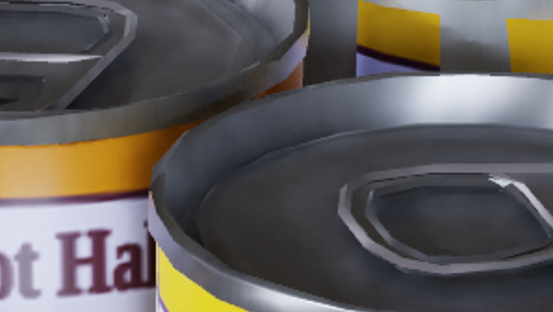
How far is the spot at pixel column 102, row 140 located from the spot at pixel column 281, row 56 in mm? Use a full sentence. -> The estimated distance from the spot at pixel column 281, row 56 to the spot at pixel column 102, row 140 is 20 mm.
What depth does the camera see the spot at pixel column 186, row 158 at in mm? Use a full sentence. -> The spot at pixel column 186, row 158 appears at a camera distance of 308 mm.
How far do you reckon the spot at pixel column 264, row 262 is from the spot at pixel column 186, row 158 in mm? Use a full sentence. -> As the crow flies, the spot at pixel column 264, row 262 to the spot at pixel column 186, row 158 is 16 mm.
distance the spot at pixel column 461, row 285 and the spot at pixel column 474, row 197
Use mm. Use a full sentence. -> The segment joining the spot at pixel column 461, row 285 and the spot at pixel column 474, row 197 has a length of 18 mm.
